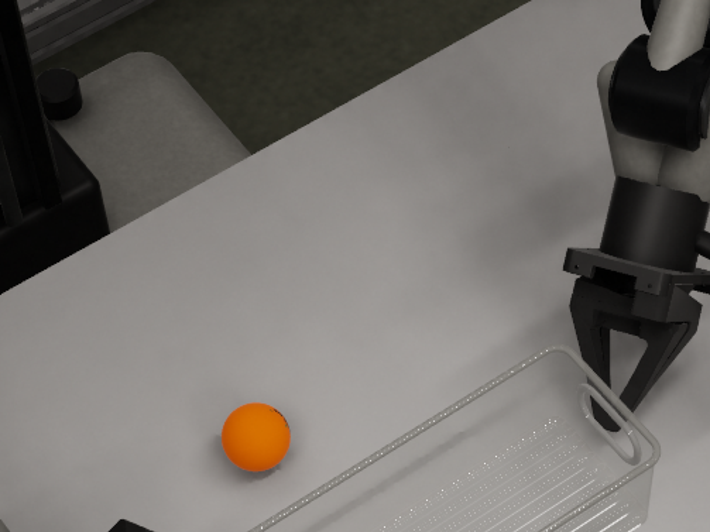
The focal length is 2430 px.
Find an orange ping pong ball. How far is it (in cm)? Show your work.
Location: (267, 445)
Opposite edges: (221, 436), (290, 436)
Apparent size = 290 - 221 = 69 px
Actual size ≈ 4.0 cm
Depth = focal length · actual size / apparent size = 2430 · 4.0 / 69 = 140.9 cm
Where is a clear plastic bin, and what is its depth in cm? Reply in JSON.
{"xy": [443, 501], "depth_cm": 142.2}
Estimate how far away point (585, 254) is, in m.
1.371
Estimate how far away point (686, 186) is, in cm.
137.8
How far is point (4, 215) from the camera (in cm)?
194.9
